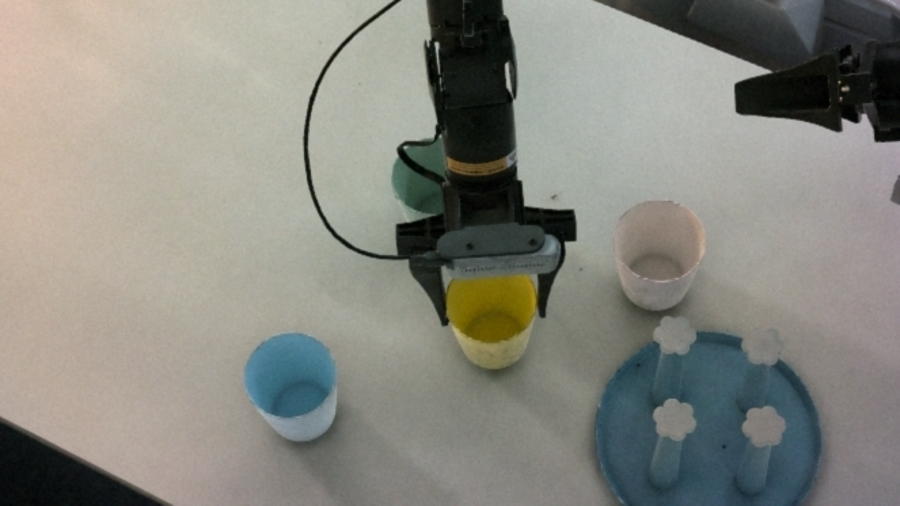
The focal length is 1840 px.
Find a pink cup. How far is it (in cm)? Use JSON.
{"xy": [669, 259], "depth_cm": 158.5}
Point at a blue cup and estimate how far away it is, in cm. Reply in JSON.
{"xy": [302, 392], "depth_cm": 156.0}
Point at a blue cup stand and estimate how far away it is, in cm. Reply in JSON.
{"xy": [735, 426], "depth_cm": 151.4}
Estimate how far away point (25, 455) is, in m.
2.364
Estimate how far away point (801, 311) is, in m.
1.557
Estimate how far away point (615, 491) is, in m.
1.489
